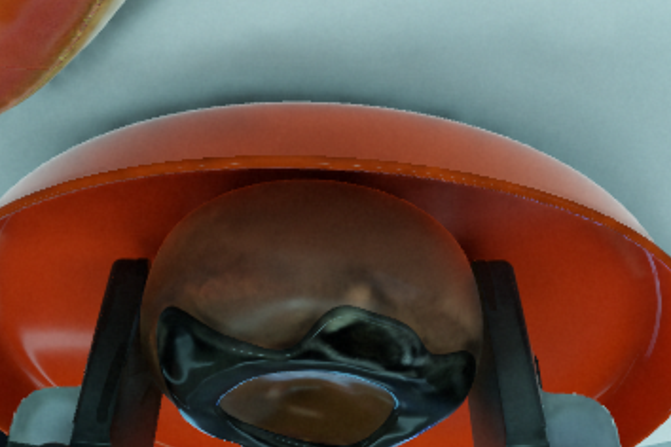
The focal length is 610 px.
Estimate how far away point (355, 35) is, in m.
0.086
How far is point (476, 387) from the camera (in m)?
0.098
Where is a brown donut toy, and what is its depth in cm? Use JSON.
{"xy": [326, 300], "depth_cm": 8.0}
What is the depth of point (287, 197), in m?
0.089
